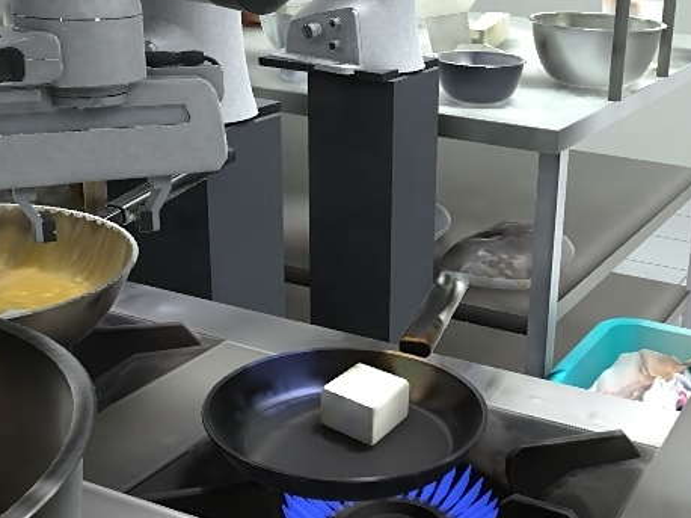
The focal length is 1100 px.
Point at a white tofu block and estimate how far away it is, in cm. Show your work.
Pixel: (350, 403)
Edge pixels: (327, 385), (402, 419)
Size in the image = sqrt((402 - 327)**2 + (419 - 385)**2) = 82 px
Actual size ~ 6.0 cm
Distance = focal length * actual size / size in the image = 1100 * 6.0 / 82 = 80.5 cm
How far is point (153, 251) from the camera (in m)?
1.240
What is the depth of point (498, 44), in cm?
241.1
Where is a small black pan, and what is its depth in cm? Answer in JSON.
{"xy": [308, 459], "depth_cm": 74.4}
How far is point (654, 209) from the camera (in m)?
2.422
